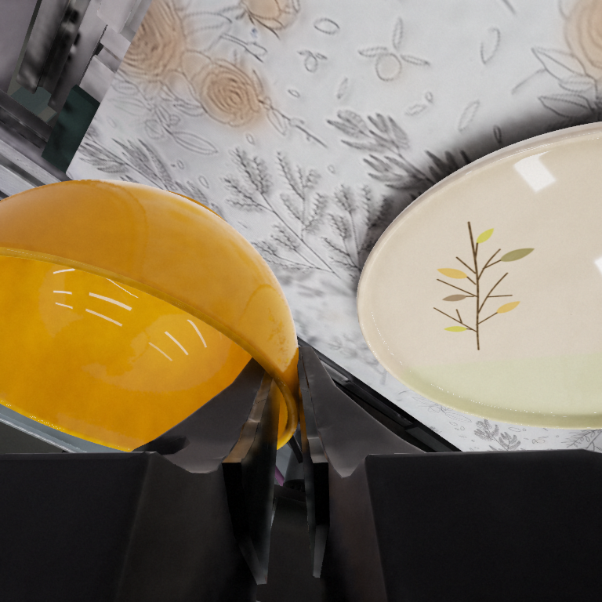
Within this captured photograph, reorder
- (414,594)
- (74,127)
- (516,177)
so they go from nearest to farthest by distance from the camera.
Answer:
1. (414,594)
2. (516,177)
3. (74,127)

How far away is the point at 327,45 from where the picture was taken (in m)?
0.166

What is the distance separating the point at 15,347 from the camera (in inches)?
6.35

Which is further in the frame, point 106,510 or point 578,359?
point 578,359

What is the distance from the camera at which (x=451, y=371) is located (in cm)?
28.6

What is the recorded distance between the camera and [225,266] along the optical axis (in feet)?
0.362

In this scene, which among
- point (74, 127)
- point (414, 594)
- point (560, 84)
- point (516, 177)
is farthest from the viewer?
point (74, 127)

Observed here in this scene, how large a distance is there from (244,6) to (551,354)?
225 mm

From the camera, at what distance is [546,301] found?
0.225m

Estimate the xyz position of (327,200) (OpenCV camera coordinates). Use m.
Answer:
(0.012, -0.047, 0.218)

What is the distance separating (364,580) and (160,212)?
92 mm

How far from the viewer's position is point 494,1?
0.476 feet

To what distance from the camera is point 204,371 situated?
7.30 inches

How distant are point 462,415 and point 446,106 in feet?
0.777

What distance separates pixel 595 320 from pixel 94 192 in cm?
22.9

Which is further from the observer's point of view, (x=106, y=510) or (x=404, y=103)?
(x=404, y=103)

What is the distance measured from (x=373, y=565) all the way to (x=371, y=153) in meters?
0.181

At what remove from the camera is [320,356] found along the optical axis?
0.339 m

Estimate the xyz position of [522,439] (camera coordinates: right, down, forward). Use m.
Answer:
(0.165, 0.103, 0.346)

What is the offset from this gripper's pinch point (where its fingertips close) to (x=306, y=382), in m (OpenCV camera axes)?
(0.006, 0.009, -0.029)

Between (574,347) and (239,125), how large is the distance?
0.668ft

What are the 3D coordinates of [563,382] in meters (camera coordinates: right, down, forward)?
(0.153, 0.048, 0.270)

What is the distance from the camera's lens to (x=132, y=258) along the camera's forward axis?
95mm

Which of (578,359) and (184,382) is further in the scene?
(578,359)

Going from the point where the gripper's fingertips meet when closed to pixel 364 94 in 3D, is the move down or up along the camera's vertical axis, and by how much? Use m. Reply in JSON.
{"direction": "up", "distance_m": 0.090}

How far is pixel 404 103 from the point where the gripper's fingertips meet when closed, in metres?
0.101

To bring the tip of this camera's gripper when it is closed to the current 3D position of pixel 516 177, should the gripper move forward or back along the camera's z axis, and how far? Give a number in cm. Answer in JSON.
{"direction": "forward", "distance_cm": 3.5}
